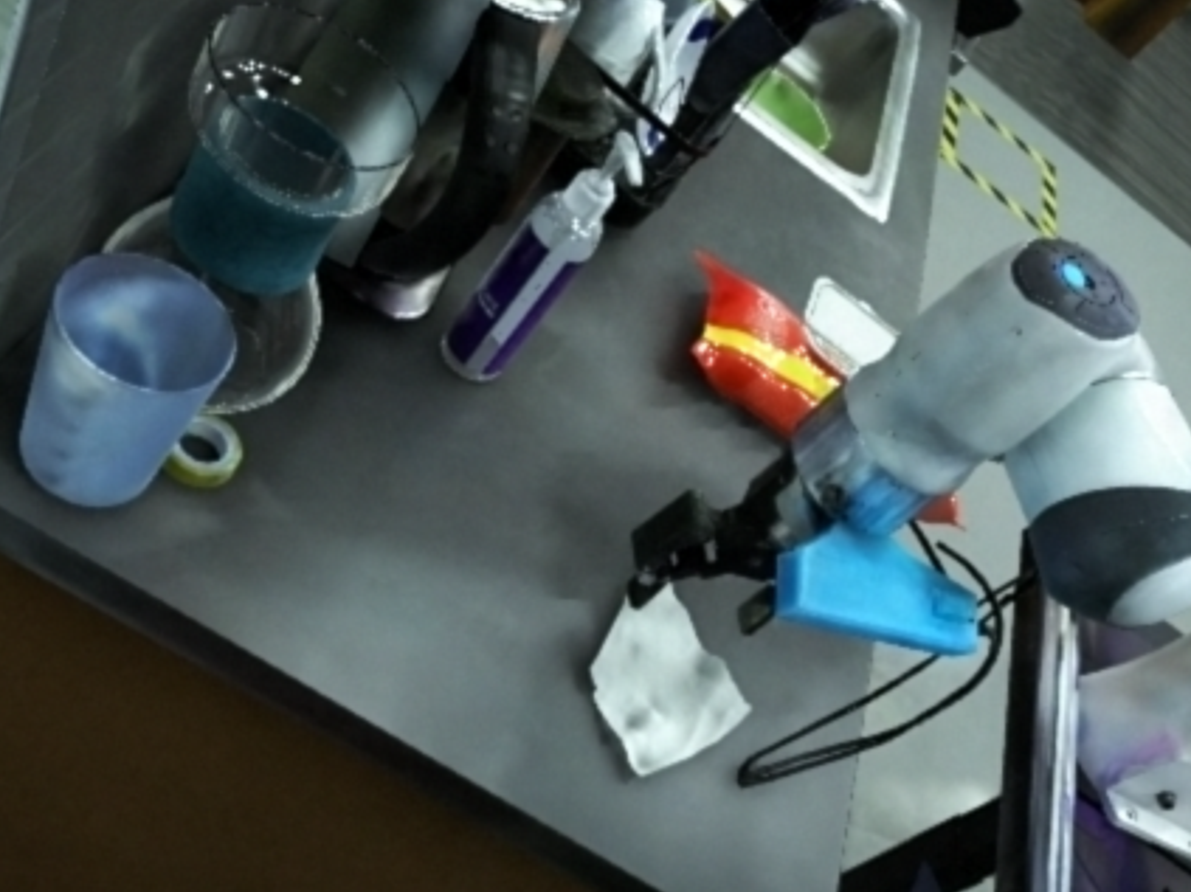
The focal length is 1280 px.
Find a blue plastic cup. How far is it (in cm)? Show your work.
Position in the image: (105, 423)
Opposite edges: (98, 506), (160, 258)
Size in pixels = √((160 − 98)² + (506 − 258)²) = 256 px
Actual size ≈ 13.7 cm
Distance = focal length × actual size ÷ size in pixels = 1280 × 13.7 ÷ 256 = 68.5 cm
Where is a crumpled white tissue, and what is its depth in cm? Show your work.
Position in the image: (674, 687)
Opposite edges: (616, 619), (695, 751)
Size in pixels = √((695 − 616)² + (751 − 619)²) = 154 px
Actual size ≈ 10.1 cm
Distance = focal length × actual size ÷ size in pixels = 1280 × 10.1 ÷ 154 = 83.9 cm
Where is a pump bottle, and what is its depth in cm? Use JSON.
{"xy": [502, 299], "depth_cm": 85.4}
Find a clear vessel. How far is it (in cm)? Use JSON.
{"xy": [325, 125], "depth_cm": 70.0}
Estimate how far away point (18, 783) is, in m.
0.91
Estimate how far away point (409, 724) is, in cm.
73.5
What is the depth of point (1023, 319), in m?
0.62
